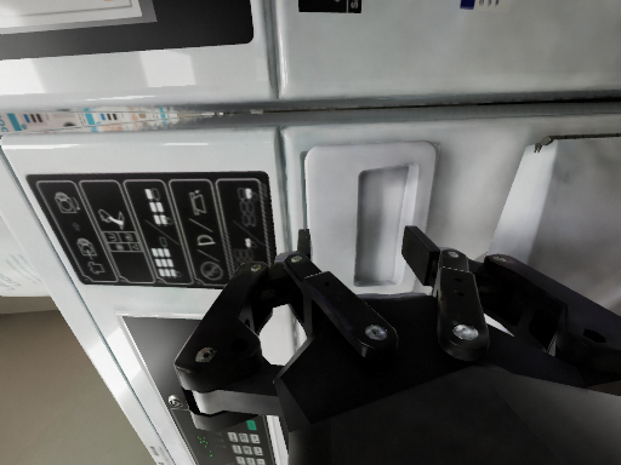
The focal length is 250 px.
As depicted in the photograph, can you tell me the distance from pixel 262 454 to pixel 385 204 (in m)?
0.41

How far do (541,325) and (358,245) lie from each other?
4.96 inches

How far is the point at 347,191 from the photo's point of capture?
18.2 centimetres

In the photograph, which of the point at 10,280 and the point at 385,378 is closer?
the point at 385,378

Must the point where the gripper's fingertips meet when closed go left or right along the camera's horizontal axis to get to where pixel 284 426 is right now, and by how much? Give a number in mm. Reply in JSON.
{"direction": "left", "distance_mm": 38}

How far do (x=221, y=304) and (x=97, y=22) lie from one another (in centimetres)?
18.9

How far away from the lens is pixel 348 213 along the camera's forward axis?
189 millimetres

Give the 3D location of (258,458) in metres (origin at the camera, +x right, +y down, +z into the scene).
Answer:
(-0.076, 0.335, 0.375)

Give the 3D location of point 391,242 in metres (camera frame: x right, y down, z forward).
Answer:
(0.069, 0.009, 0.216)

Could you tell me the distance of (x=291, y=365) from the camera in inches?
2.81

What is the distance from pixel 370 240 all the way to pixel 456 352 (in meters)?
0.15

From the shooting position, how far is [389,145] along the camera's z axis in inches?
6.83

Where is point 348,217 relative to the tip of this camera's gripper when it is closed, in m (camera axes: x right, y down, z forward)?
(-0.002, -0.015, 0.018)

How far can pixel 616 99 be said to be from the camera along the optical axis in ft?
2.20

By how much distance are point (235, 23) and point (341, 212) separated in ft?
0.43

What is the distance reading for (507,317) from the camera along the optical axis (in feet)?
0.37

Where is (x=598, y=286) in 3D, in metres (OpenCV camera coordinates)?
(0.186, 0.035, 0.164)

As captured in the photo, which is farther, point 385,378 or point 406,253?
point 406,253

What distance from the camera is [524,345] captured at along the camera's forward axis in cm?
7.7

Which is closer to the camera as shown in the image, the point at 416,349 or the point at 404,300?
the point at 416,349

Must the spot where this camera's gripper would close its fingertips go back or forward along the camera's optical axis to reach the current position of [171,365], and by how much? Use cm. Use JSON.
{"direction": "forward", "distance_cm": 11.8}

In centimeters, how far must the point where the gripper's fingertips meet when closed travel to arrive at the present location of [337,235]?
2.5

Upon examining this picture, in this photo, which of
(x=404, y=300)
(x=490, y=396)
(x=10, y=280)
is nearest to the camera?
(x=490, y=396)

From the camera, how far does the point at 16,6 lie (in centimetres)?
15.1

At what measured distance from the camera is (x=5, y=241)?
28.5cm

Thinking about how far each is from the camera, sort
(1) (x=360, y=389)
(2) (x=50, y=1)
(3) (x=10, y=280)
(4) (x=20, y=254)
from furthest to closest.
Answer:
(3) (x=10, y=280)
(4) (x=20, y=254)
(2) (x=50, y=1)
(1) (x=360, y=389)
